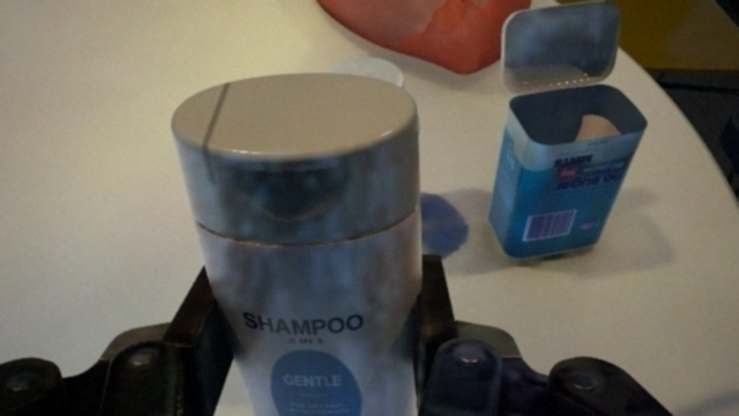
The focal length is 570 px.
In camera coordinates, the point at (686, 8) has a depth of 1212 millimetres.
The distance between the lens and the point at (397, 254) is 110 millimetres.
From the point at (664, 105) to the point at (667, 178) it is 80 millimetres.
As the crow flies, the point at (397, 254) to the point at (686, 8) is 1362 millimetres.
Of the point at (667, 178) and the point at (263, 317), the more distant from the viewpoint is the point at (667, 178).
